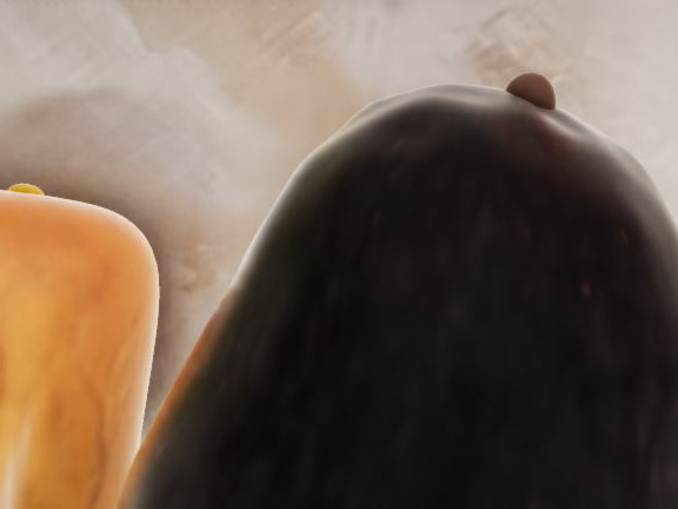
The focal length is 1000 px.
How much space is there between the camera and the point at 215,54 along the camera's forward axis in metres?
0.160

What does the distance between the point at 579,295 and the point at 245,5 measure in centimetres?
10.8

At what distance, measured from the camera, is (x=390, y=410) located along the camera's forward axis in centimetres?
6.2

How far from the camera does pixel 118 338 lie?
0.451 ft

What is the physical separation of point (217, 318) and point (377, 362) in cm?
1.8

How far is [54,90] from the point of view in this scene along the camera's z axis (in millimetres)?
162

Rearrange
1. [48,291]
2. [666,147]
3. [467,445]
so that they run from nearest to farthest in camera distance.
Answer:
[467,445]
[48,291]
[666,147]

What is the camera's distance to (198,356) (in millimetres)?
77

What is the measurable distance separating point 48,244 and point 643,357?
3.55 inches

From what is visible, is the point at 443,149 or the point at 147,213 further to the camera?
the point at 147,213

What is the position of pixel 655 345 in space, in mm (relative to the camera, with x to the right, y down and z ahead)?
(21, 6, 65)

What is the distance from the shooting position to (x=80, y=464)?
0.136 metres

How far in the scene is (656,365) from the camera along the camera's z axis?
6.5 centimetres

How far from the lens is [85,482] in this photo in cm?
13.7

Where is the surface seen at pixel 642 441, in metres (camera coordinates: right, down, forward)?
(0.019, 0.012, 0.063)

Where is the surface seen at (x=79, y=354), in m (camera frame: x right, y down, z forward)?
(-0.034, 0.013, 0.133)

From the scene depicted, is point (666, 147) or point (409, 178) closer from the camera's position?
point (409, 178)

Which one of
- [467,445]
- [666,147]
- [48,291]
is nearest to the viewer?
[467,445]

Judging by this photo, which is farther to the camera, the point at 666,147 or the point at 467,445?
the point at 666,147

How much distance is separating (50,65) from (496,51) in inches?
2.82

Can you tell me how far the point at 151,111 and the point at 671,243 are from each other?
0.108 metres

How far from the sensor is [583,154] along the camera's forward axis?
0.238ft

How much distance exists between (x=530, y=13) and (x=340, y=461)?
0.366 feet
